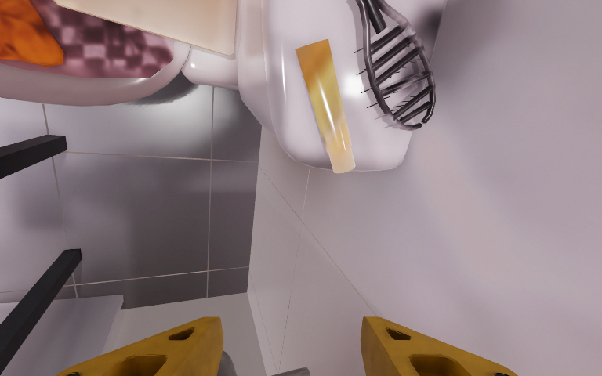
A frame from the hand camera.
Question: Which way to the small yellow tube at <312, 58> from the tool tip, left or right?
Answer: right

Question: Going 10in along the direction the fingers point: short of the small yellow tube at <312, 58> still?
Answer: nope

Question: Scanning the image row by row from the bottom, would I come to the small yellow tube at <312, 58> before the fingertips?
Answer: nope

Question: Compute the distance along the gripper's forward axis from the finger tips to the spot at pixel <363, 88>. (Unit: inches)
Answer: approximately 7.2in

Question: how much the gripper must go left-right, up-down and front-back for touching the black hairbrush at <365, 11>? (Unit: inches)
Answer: 2.0in right, 5.2in up and 6.3in forward

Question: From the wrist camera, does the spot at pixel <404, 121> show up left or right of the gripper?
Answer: right

